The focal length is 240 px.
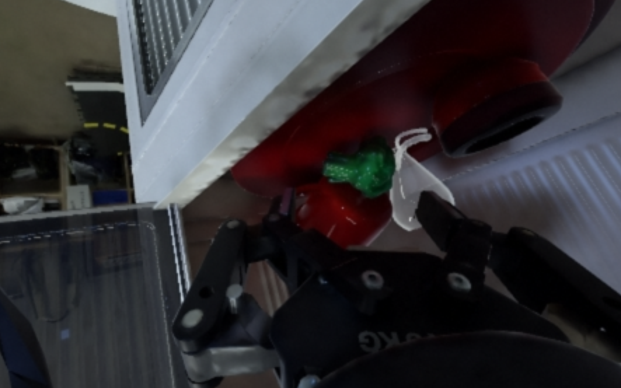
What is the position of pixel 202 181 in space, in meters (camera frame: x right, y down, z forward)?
(-0.059, -0.007, 0.125)

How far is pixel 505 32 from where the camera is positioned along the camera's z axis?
0.396 ft

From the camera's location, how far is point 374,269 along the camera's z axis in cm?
7.5

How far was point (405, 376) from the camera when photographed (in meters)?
0.04

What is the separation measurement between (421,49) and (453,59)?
0.146 ft

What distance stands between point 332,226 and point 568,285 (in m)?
0.15

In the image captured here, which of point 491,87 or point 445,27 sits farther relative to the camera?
point 491,87

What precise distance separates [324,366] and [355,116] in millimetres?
157

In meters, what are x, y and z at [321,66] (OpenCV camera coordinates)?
(0.003, -0.040, 0.073)

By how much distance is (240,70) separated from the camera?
0.09 metres

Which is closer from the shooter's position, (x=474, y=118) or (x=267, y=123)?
(x=267, y=123)

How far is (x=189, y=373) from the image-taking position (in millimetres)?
67

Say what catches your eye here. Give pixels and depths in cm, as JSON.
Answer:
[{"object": "dark red lid", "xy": [522, 100], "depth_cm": 13.2}, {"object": "toy broccoli", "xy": [373, 182], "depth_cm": 19.3}]

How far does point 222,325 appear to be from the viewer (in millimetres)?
70

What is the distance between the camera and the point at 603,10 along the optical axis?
13.1 cm

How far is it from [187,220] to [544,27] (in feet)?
0.85

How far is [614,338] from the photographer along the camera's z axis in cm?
6.9

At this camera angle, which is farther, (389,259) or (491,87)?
(491,87)
